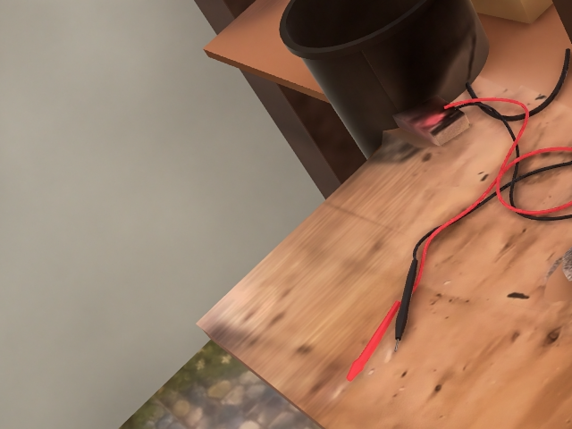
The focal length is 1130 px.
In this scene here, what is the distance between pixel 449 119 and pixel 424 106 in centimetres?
5.1

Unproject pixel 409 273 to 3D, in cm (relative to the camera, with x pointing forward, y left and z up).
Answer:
(113.2, -12.4, -6.0)

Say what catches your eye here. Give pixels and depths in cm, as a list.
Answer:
- black cable [561, 80]: 124.5 cm
- small rectangular block [434, 127]: 127.4 cm

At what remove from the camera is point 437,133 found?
49.94 inches

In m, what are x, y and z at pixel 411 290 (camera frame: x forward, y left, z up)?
(1.119, -0.124, -0.076)

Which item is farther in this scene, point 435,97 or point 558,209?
point 435,97

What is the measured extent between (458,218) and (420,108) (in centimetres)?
19.6

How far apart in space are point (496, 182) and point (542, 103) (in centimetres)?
12.6

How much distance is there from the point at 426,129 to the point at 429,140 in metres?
0.018

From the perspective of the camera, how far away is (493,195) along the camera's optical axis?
3.834 feet

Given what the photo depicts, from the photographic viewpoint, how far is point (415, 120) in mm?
1303

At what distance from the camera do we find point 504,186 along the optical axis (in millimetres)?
1169

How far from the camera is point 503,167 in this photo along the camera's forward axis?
1181mm

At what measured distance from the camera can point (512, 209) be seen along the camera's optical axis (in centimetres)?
113.4

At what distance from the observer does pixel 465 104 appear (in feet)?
4.175

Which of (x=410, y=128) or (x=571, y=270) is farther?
(x=410, y=128)

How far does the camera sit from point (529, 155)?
1180 millimetres

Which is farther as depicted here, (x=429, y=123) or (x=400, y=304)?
(x=429, y=123)
